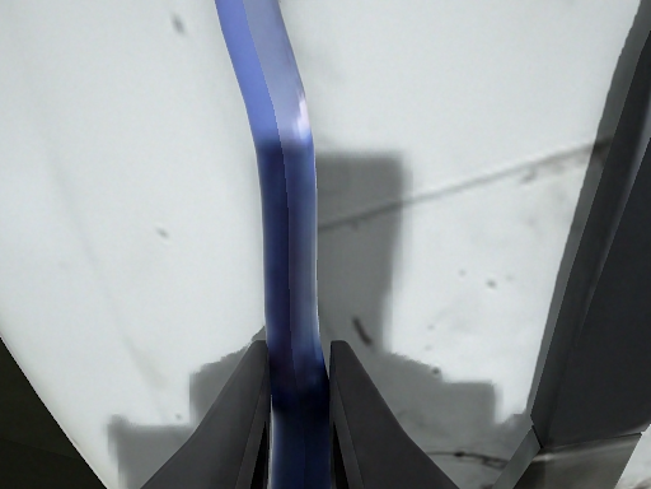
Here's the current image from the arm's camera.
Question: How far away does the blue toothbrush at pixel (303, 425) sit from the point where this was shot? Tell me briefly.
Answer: Somewhere near 10.8 cm.

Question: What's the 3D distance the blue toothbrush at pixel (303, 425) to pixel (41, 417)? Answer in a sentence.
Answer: My estimate is 136.0 cm.

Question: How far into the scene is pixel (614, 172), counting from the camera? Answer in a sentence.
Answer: It's roughly 9.2 cm from the lens.

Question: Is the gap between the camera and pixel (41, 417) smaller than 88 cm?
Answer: no

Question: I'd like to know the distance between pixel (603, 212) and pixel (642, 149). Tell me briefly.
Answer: About 1.5 cm, straight-line.

